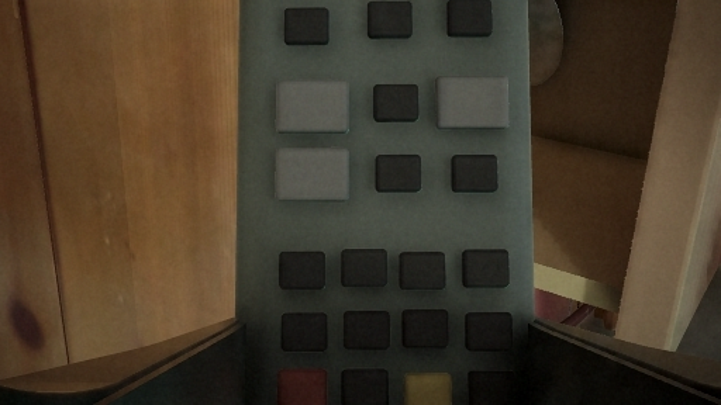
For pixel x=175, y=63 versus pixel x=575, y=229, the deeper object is pixel x=575, y=229.
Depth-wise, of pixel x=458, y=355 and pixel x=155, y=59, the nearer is pixel x=458, y=355.
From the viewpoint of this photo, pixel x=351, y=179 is 11.9 cm away.
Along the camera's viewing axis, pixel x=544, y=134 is 42.6 cm out.
